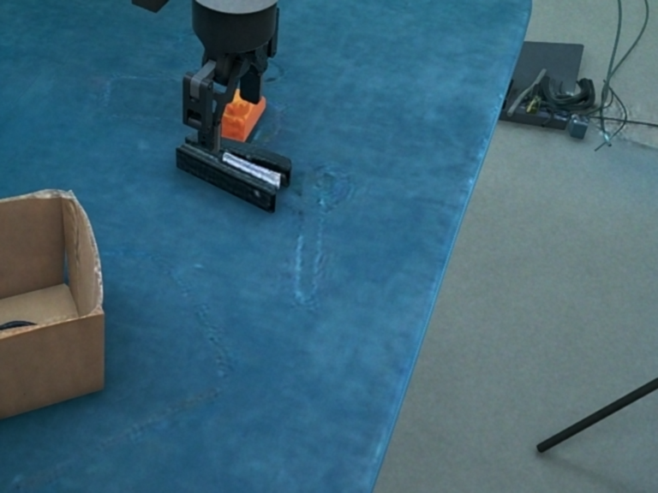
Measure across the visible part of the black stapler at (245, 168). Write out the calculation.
Physical size ~ 10.8 cm
Edges: (185, 139), (279, 185)
Size in the image = sqrt((279 - 185)**2 + (185 - 139)**2) = 105 px
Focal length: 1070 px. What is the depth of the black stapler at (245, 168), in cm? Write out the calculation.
Depth = focal length * physical size / size in the image = 1070 * 10.8 / 105 = 110.1 cm
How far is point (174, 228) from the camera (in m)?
1.053
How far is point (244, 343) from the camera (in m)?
0.968
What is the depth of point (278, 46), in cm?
125.4
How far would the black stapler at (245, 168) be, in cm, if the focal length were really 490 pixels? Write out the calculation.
Depth = focal length * physical size / size in the image = 490 * 10.8 / 105 = 50.4 cm
